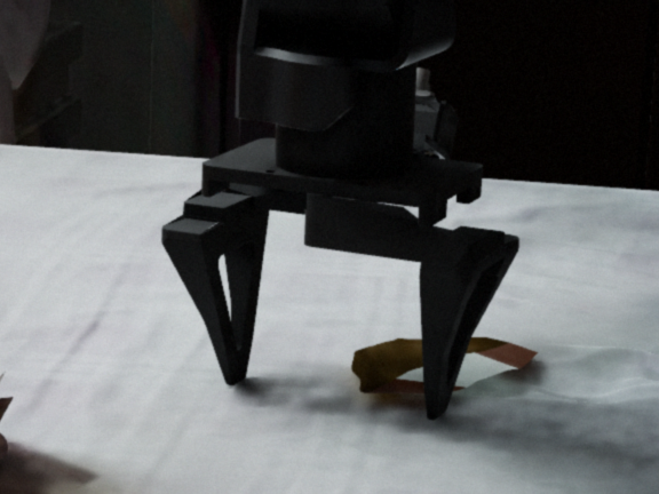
Q1. Estimate depth: point x=204, y=315.
A1. around 0.93m

Q2. Estimate depth: point x=632, y=315.
A2. around 1.09m

Q3. Estimate depth: point x=656, y=133.
A3. around 2.66m

Q4. Estimate depth: point x=526, y=140.
A4. around 2.68m

Q5. Estimate depth: point x=199, y=200.
A5. around 0.93m

Q6. Estimate depth: point x=584, y=30.
A6. around 2.64m

Q7. How much distance separates the camera from point x=621, y=110?
A7. around 2.66m

Q8. What's the 3D distance point x=199, y=200 to point x=526, y=140?
A8. around 1.78m

